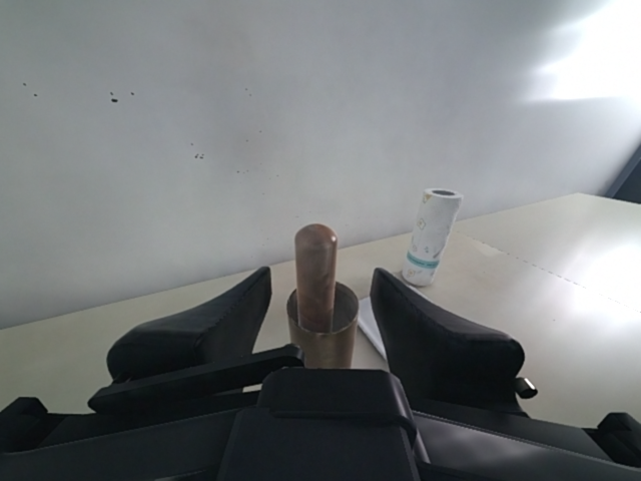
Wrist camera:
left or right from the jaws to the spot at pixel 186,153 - Left.
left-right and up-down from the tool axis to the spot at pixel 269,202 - 5.4 inches to the left; 1.6 inches down.
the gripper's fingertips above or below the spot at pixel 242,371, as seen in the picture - Above.
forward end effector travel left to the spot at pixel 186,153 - 13.6 inches.
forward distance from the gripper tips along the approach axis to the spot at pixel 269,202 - 16.8 inches.
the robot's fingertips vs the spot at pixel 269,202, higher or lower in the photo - Lower.
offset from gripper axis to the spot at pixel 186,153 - 10.9 inches to the left; 3.0 inches up.
